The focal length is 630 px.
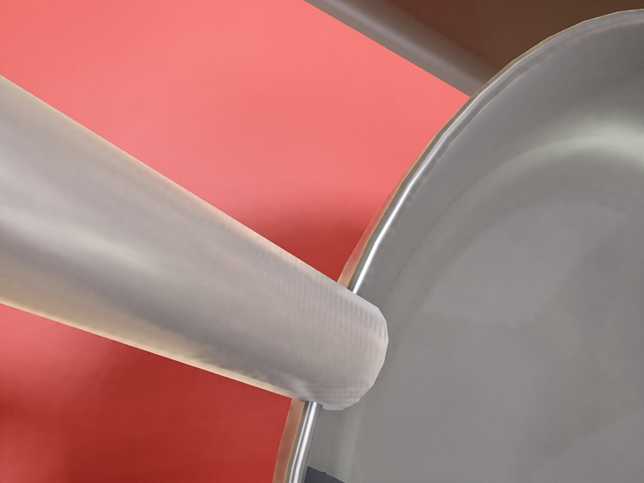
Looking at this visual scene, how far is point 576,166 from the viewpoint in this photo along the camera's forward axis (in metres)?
0.183

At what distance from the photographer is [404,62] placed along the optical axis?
0.308m

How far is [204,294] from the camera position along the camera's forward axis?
0.248 ft

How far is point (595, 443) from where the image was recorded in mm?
185

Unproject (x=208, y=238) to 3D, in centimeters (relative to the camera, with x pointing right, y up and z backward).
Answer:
(-1.4, 0.0, -7.7)

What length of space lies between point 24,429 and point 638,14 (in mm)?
220

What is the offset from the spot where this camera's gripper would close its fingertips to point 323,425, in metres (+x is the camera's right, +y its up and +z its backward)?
(0.004, 0.009, -0.015)

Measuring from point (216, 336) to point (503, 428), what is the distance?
11.5cm

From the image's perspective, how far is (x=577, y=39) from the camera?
0.129 metres

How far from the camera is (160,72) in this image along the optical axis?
252 mm

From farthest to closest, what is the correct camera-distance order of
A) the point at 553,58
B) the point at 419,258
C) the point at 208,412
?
1. the point at 208,412
2. the point at 419,258
3. the point at 553,58

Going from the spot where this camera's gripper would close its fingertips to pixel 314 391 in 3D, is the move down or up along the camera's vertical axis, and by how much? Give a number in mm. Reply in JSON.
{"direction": "up", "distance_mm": 27}

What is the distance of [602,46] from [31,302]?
134 mm

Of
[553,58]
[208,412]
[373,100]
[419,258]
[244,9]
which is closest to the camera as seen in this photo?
[553,58]

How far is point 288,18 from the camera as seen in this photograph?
283mm

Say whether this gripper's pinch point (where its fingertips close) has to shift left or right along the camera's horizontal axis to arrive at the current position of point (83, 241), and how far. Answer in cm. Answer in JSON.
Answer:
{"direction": "left", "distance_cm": 2.2}

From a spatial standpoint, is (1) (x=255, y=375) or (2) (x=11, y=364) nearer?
(1) (x=255, y=375)

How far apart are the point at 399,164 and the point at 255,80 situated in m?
0.078

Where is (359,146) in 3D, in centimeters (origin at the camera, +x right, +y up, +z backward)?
(1.7, 4.4, -29.0)

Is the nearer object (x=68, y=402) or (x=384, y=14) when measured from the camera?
(x=68, y=402)

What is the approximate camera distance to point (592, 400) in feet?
0.610

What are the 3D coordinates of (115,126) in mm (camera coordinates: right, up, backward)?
(-80, 44, -242)

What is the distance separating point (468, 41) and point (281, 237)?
0.138 meters

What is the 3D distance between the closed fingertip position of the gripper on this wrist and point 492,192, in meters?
0.092

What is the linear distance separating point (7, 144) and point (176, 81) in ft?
0.662

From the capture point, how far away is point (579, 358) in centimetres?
18.4

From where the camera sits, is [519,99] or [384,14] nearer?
[519,99]
